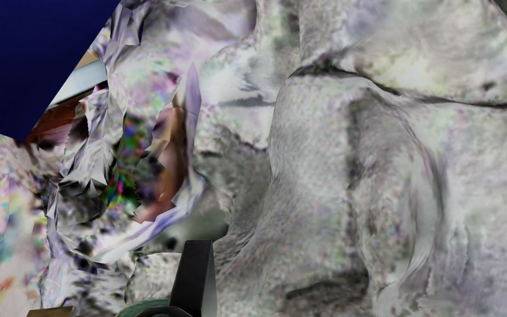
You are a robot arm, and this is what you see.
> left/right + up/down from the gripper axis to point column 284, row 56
The gripper should go 0.9 in left and 1.9 in up.
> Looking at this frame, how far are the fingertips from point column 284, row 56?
Around 2.8 in to point column 284, row 56.
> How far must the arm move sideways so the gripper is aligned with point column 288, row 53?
It comes to 0.8 in left.
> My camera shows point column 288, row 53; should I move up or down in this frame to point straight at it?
Go up to aim at point column 288, row 53.
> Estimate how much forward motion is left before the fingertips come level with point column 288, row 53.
About 1.9 in, forward only.
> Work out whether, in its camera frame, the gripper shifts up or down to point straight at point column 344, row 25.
I'd say up.
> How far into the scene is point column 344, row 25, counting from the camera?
I'd say 6.8 in.
